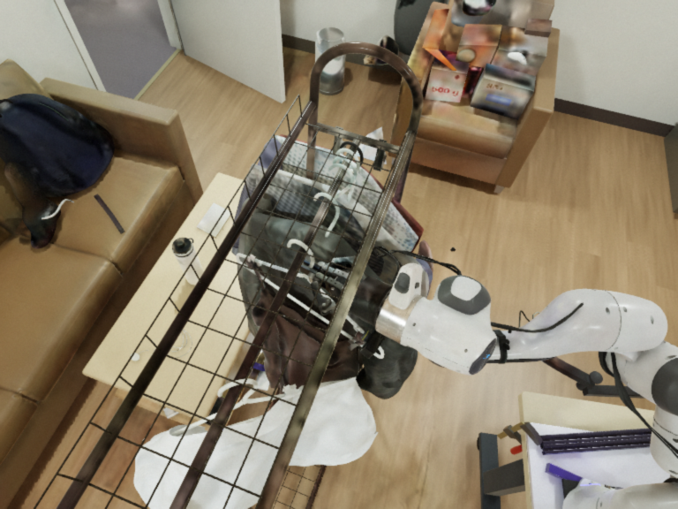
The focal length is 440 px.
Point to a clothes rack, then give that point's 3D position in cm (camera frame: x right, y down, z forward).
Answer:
(331, 334), at (-1.1, 11.4, 63.2)

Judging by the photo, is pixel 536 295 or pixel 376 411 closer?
pixel 376 411

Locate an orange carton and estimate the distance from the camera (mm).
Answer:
[484,48], 2295 mm

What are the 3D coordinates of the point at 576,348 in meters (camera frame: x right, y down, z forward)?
(0.416, 0.165, 0.779)

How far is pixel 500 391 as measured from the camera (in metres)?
2.123

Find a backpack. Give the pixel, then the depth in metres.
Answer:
(75, 162), 1.972 metres

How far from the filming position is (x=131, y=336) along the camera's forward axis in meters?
1.704

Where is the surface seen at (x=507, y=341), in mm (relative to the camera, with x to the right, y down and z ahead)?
(309, 160, 815)

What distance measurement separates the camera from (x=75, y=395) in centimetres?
189.8

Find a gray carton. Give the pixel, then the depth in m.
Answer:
[493,85], 2.293 m

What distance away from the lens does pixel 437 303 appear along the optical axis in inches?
28.59

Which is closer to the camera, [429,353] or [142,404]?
[429,353]

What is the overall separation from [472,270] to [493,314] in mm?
269

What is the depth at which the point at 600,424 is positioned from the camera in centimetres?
133.8

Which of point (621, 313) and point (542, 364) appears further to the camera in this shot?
point (542, 364)

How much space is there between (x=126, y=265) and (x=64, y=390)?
22.12 inches

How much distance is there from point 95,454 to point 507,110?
7.960 feet

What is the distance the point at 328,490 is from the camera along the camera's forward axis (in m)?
1.864

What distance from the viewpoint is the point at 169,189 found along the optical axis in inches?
85.16

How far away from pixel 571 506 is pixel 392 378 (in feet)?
1.903

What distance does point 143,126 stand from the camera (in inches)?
80.55
